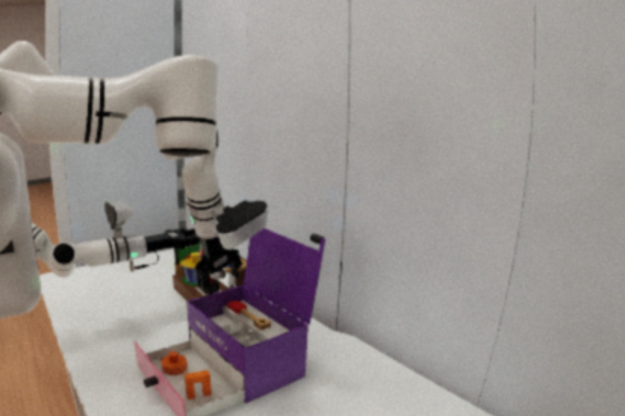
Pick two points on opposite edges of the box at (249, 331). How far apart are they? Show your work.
Real size: about 36.5 cm
Endpoints: (168, 406), (320, 267)
Size in pixels = sqrt((320 - 168)^2 + (406 - 267)^2) = 206 px
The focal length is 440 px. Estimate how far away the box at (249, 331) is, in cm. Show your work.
Distance = focal length * real size / size in pixels = 440 * 36.5 / 206 = 78.0 cm
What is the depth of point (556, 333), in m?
0.578
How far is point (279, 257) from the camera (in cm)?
86.8
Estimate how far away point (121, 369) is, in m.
0.840
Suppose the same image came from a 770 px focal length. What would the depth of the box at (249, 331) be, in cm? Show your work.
Distance = focal length * real size / size in pixels = 770 * 36.5 / 206 = 136.4 cm
